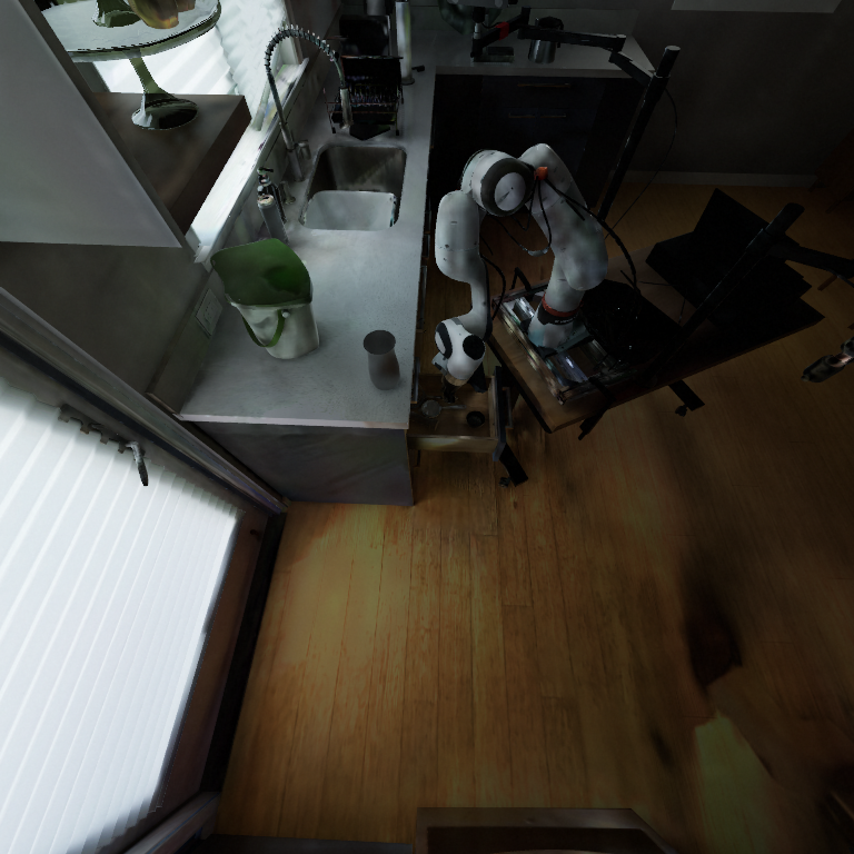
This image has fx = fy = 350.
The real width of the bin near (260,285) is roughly 0.19 meters.
